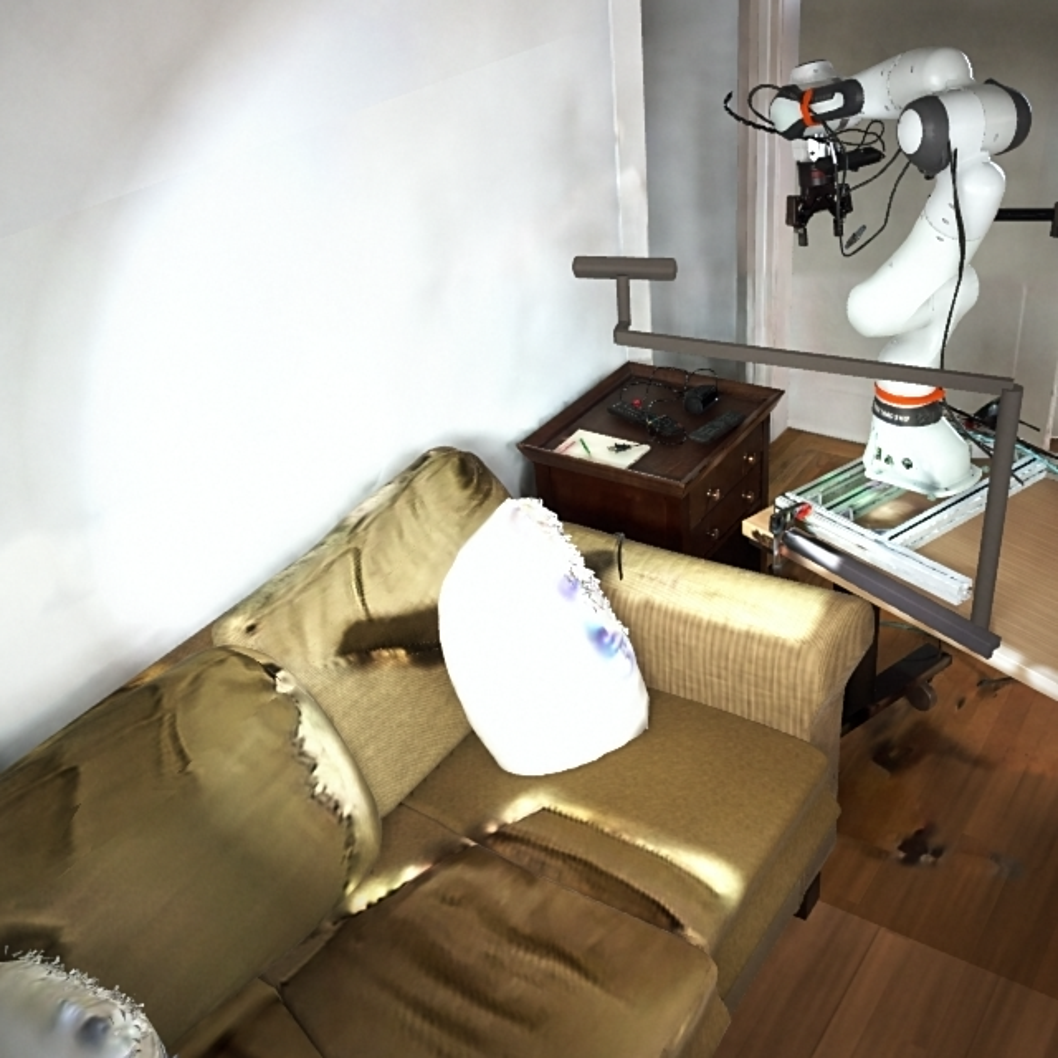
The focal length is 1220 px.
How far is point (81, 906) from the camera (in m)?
1.61
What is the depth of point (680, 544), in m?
2.65
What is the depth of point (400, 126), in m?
2.25
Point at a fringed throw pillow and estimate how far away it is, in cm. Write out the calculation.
Location: (528, 665)
Edge pixels: (476, 530), (590, 760)
Span in the image = √((590 - 476)² + (760 - 530)²) = 257 px
Physical span ≈ 44.4 cm
Depth = focal length × physical span / span in the image = 1220 × 44.4 / 257 = 210.8 cm
